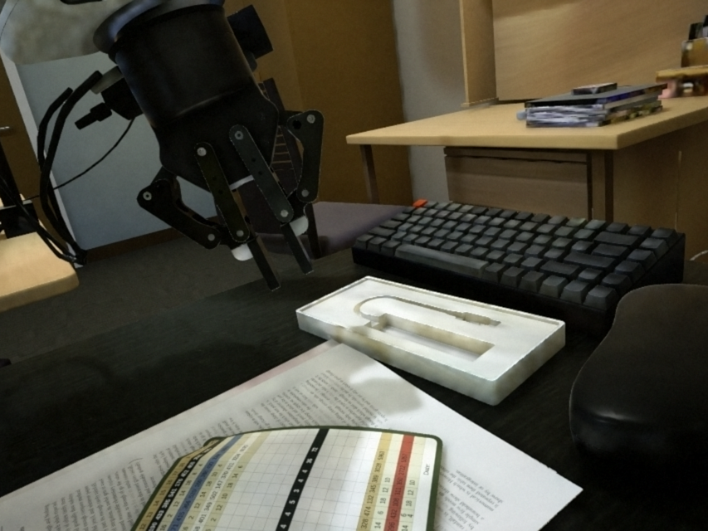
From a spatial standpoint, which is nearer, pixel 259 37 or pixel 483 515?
pixel 483 515

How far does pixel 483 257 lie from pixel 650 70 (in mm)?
1570

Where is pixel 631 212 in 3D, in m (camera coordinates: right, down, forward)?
(0.692, -0.131, 1.293)

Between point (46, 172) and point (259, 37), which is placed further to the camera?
point (259, 37)

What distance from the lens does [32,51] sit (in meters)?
0.277

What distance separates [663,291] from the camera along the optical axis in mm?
334

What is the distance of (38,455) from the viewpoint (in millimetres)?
345

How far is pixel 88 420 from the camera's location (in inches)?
14.84

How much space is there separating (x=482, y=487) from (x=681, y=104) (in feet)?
4.610

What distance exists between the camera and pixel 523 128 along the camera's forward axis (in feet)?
4.515

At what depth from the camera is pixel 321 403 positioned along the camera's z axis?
1.135 ft

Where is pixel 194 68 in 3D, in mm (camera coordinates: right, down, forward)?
(-92, -114, 297)

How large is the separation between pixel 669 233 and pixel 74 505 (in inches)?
18.15

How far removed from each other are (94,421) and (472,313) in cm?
29.7

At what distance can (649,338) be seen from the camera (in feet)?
0.927

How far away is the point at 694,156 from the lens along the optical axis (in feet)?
4.587

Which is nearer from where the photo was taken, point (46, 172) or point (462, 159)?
point (46, 172)
